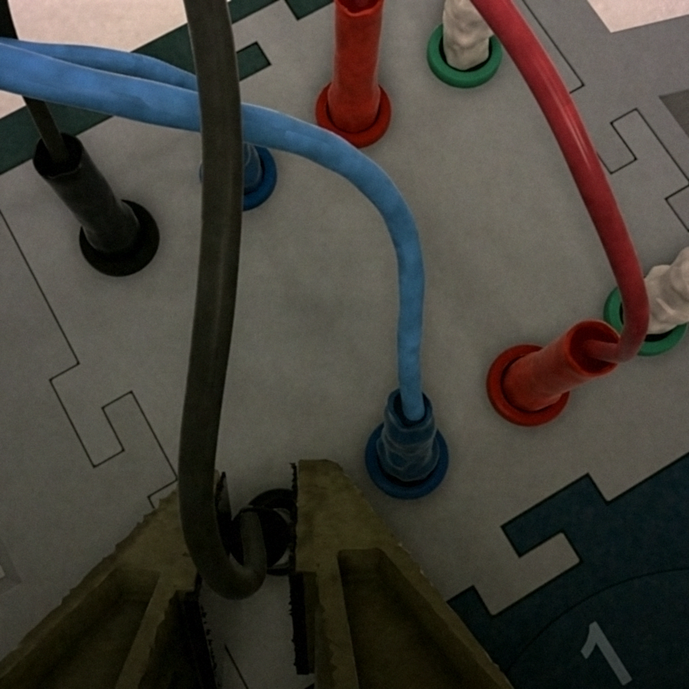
Operator: What's the z-distance of the red plug @ (552, 379) from the camera (inches)? Say it as you would aloud.
Robot: Four inches
Operator: What's the z-distance of the blue plug @ (402, 456) from the camera (inches)? Say it as you would aloud.
Robot: Four inches
Operator: What's the z-distance of the spot at (289, 438) from the camera (inches)? Say it as you would aloud.
Robot: Five inches
Operator: What's the z-distance of the spot at (465, 173) from the camera (inches)? Say it as you would aloud.
Robot: Five inches
Operator: What's the z-distance of the black plug @ (94, 202) from the camera (inches)? Say it as you would aloud.
Robot: Four inches
Operator: What's the z-distance of the spot at (154, 252) from the camera (inches)? Say it as you would aloud.
Robot: Five inches
